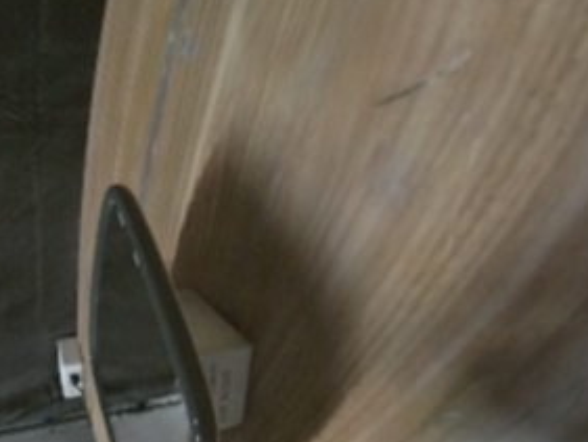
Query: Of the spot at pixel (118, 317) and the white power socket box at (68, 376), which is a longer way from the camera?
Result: The white power socket box at (68, 376)
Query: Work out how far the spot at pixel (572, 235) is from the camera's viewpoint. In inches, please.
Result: 3.3 inches
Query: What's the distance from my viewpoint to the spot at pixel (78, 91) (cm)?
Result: 48.9 centimetres
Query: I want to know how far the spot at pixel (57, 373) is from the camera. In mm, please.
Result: 825 millimetres
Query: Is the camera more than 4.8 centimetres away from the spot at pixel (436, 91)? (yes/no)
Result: Yes
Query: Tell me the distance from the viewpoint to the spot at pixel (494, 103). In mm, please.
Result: 100 millimetres
